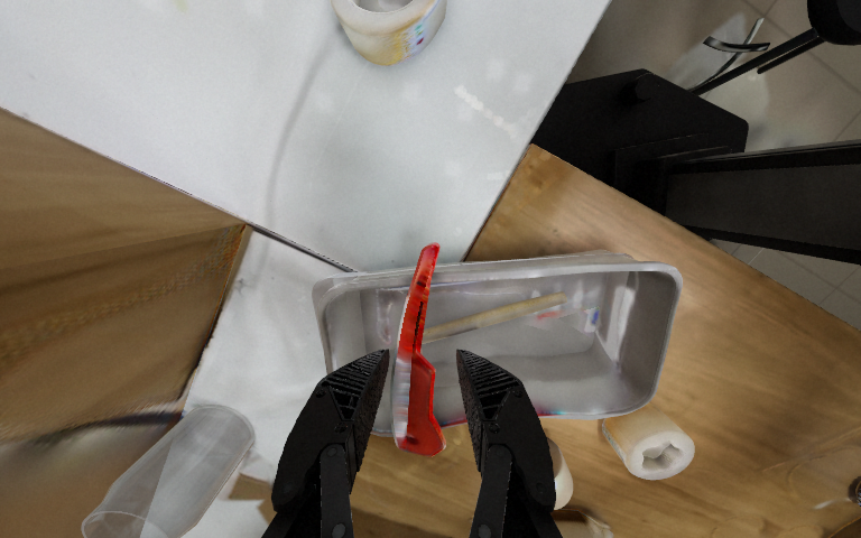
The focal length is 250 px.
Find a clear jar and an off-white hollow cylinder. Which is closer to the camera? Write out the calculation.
Clear jar: at (182, 469), depth ≈ 22.1 cm
Off-white hollow cylinder: at (666, 445), depth ≈ 26.7 cm
Depths: 22.1 < 26.7
Closer: clear jar
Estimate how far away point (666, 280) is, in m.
0.177
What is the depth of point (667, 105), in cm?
60.3
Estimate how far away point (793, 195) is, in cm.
36.5
